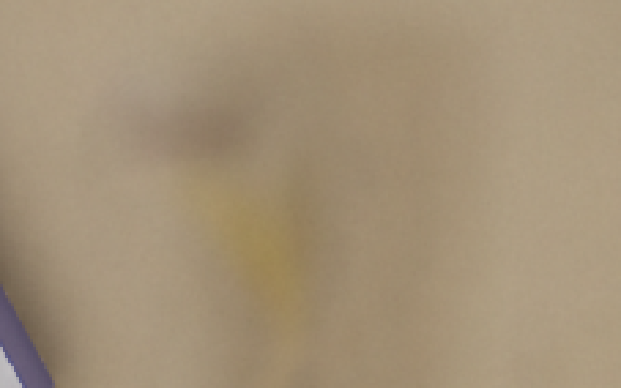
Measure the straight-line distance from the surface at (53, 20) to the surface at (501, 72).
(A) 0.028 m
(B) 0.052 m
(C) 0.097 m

B

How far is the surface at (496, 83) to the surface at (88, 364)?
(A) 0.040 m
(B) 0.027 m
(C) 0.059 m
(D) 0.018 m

C

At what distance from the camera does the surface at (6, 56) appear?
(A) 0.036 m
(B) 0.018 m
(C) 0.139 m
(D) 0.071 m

C

